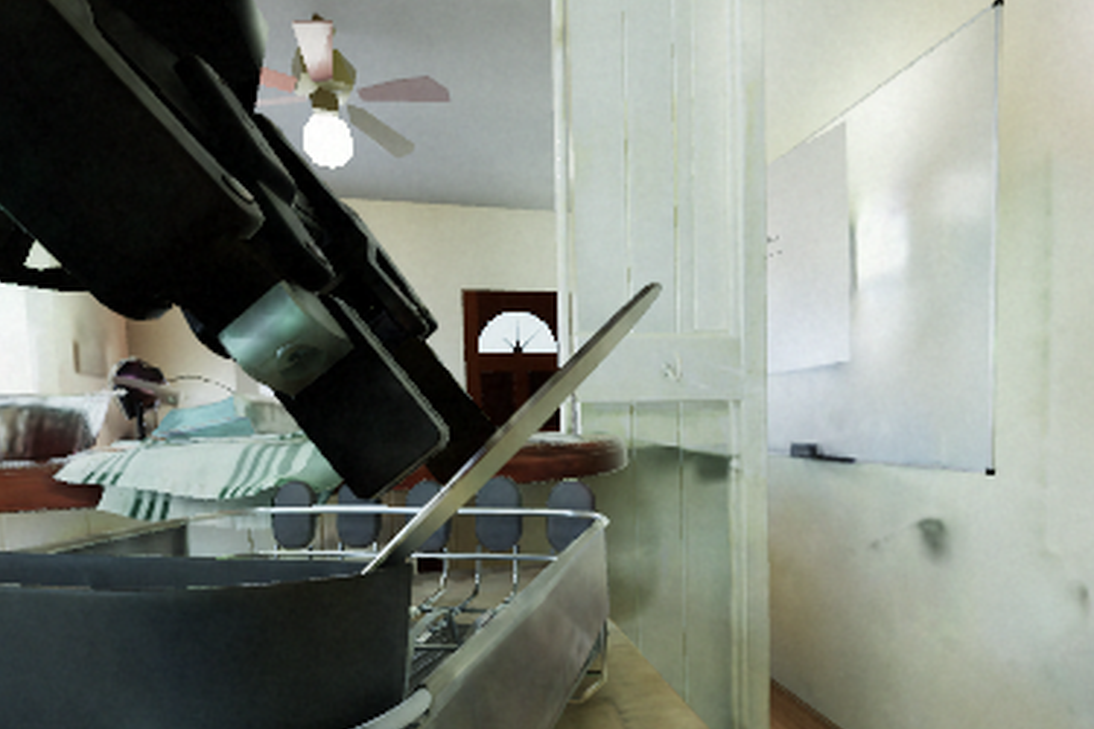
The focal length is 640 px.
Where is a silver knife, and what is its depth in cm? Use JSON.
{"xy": [611, 330], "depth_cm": 15.6}
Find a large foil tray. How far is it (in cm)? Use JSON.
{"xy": [1, 435], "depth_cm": 60.2}
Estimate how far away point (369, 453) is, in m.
0.125
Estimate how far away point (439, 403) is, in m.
0.174
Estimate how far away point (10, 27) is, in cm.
9.1
